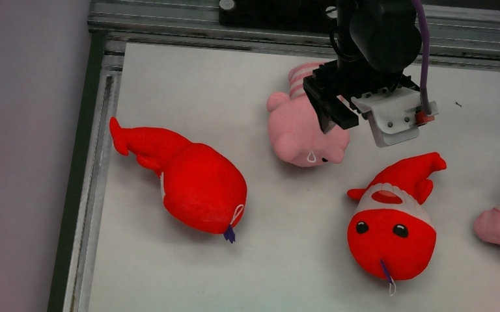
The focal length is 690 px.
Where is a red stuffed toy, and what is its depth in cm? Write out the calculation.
Pixel: (398, 230)
Opposite edges: (353, 215), (434, 227)
Span in the image = sqrt((434 - 353)**2 + (227 - 215)**2) = 82 px
Physical span ~ 10.4 cm
Distance from the camera = focal length * physical span / span in the image = 690 * 10.4 / 82 = 87.5 cm
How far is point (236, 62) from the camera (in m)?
1.100
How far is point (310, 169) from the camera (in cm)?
101.5
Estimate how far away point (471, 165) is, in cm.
104.4
